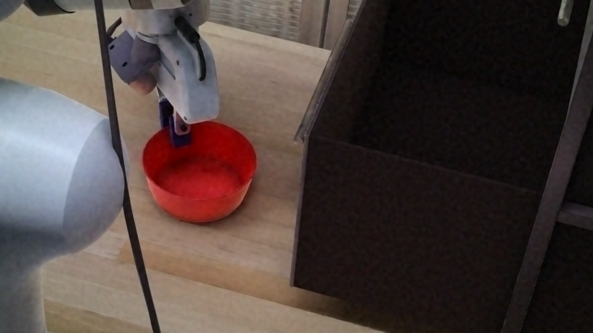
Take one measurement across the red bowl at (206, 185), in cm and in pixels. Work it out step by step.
Physical size ≈ 11.5 cm
Edge pixels: (146, 179), (256, 164)
Size in the image = √((256 - 146)² + (179 - 164)²) = 111 px
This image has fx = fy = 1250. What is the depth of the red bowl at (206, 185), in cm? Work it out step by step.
Depth = focal length · physical size / size in the image = 1250 · 11.5 / 111 = 129.5 cm
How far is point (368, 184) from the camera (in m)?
1.05
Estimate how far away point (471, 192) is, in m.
1.03
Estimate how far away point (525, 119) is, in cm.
136.1
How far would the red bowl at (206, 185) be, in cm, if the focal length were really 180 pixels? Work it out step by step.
Depth = focal length · physical size / size in the image = 180 · 11.5 / 111 = 18.6 cm
